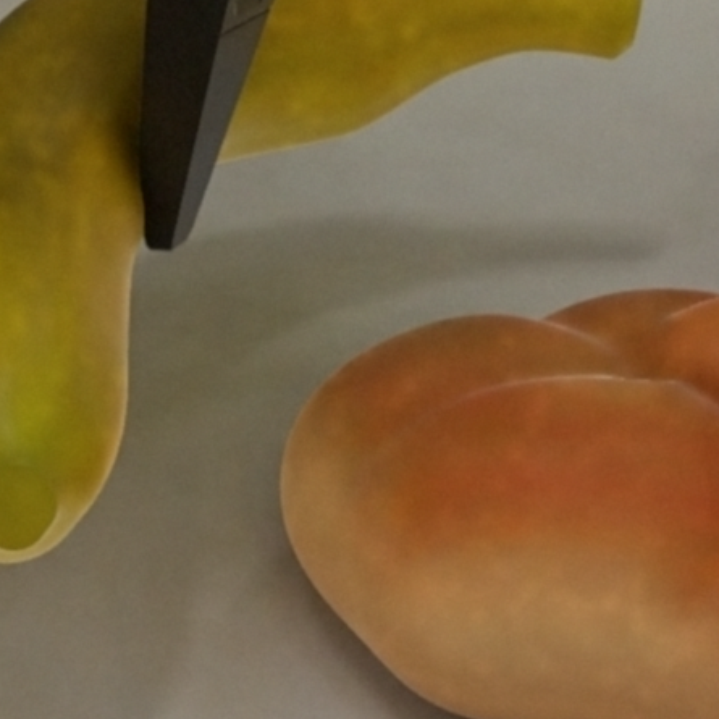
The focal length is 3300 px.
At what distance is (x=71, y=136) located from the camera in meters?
0.45

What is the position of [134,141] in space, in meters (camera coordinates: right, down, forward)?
(-0.032, -0.031, 0.470)

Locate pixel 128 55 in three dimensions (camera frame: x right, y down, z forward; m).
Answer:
(-0.033, -0.044, 0.477)

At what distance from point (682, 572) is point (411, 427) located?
0.04 meters

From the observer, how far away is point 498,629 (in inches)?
15.51

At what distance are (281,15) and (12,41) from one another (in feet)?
0.16

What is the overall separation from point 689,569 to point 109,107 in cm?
12.2

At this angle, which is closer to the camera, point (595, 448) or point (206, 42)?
point (595, 448)

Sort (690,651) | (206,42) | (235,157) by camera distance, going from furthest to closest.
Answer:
(235,157), (206,42), (690,651)

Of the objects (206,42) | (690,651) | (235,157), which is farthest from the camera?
(235,157)

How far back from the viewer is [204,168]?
1.551 ft

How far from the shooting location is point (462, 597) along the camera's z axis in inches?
15.56

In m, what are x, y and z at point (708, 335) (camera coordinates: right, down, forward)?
(0.044, -0.003, 0.421)

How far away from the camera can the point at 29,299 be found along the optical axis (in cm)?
40.3

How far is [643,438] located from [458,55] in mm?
139

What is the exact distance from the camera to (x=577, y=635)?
0.39m

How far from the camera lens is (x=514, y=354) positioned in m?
0.42

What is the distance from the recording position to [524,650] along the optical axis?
1.292 ft

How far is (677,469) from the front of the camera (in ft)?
1.31

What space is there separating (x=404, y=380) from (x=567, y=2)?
0.393 ft

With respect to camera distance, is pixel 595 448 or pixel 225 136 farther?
pixel 225 136
